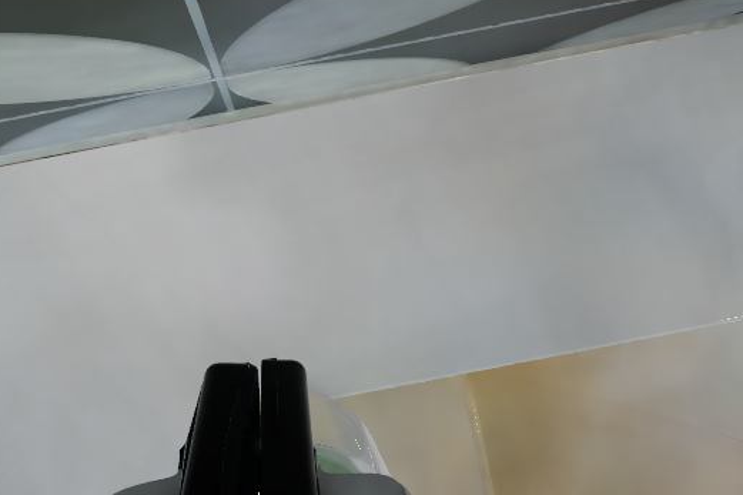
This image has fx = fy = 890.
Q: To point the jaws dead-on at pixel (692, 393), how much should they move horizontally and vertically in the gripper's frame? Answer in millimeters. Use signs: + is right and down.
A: 225, 165
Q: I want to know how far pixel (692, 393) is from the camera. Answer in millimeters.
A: 486
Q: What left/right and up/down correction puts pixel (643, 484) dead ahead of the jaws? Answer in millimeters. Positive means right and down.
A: 198, 211
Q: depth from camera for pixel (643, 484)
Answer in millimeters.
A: 483
